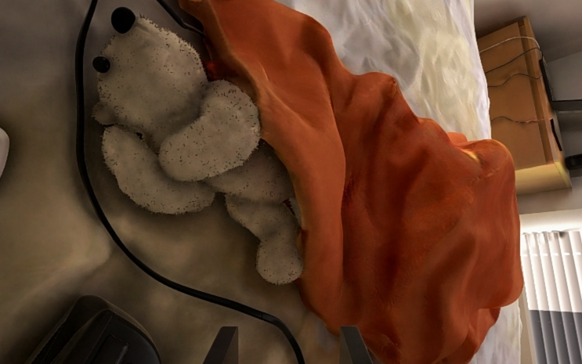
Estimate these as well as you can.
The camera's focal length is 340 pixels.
Say the depth of pixel (151, 41). Answer in centimeters.
17.6 centimetres
distance camera the orange blanket @ (399, 201)
Answer in centimeters.
31.4 centimetres
the white plush toy @ (159, 99) further from lens than pixel (402, 313)
no
How long would a straight line from the white plush toy @ (159, 99) to the orange blanket @ (399, 201) be? Answer in centimeters.
22.3 centimetres
quick q: pixel (193, 114) under 36 centimetres from the cam?
yes
